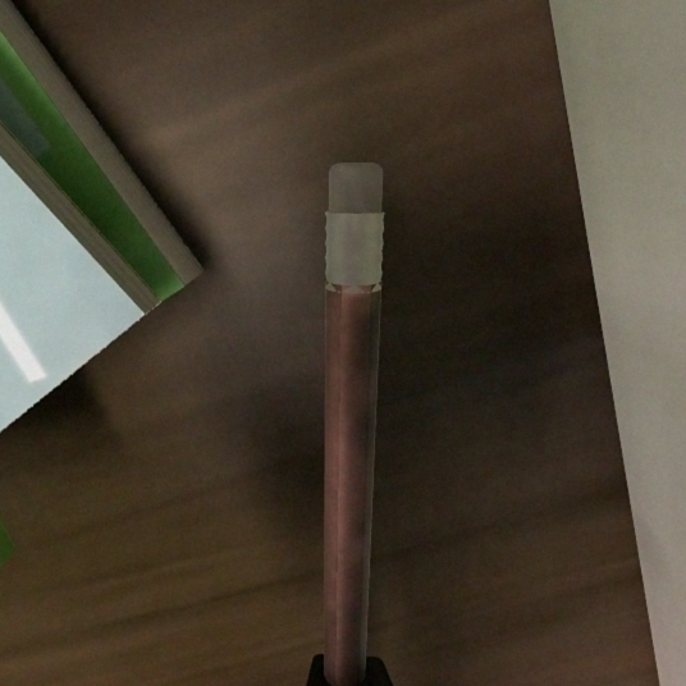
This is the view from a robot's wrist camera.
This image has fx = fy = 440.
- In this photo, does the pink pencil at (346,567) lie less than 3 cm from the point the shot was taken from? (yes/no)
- No
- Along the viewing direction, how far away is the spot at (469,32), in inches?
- Somewhere near 4.3 in.
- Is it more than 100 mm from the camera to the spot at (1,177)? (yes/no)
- No
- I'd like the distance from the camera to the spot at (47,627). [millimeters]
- I'd estimate 168 mm.
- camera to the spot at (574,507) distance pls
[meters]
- It's 0.160 m away.
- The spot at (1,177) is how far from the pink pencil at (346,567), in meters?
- Roughly 0.087 m in a straight line.
